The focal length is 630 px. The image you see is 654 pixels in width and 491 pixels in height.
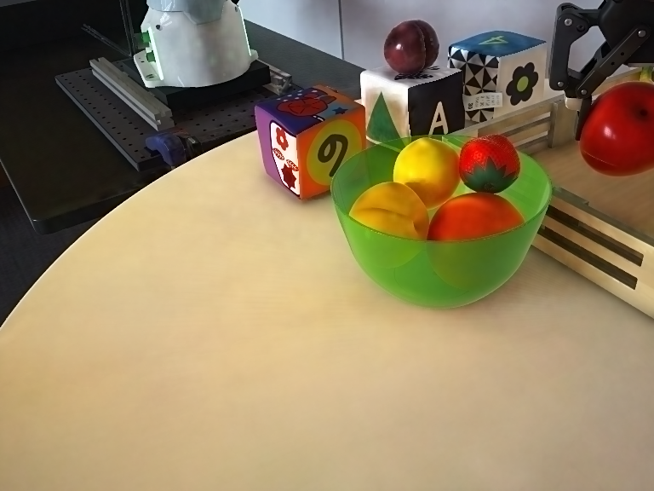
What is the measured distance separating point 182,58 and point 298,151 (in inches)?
17.02

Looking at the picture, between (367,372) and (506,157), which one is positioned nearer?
(367,372)

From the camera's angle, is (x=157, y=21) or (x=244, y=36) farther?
(x=244, y=36)

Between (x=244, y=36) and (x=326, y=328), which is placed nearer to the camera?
(x=326, y=328)

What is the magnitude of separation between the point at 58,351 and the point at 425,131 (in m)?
0.400

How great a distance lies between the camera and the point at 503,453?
36.0cm

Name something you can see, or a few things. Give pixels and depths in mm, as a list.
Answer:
- dark purple plum (421, 50): 619 mm
- red fruit (500, 160): 451 mm

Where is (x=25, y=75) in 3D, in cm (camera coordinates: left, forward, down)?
(57.6, 121.0, -32.4)

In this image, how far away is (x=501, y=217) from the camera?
437 millimetres

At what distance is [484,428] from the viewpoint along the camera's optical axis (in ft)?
1.232

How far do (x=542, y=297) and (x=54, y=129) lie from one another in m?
0.801

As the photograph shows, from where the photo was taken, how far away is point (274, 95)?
999 millimetres

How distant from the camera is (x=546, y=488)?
0.340m

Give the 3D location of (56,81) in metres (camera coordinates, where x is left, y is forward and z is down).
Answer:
(0.492, 1.153, -0.298)

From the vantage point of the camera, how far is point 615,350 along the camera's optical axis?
16.49 inches

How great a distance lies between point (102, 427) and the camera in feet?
1.306

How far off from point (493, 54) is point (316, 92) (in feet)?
0.654

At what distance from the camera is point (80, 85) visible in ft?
3.610
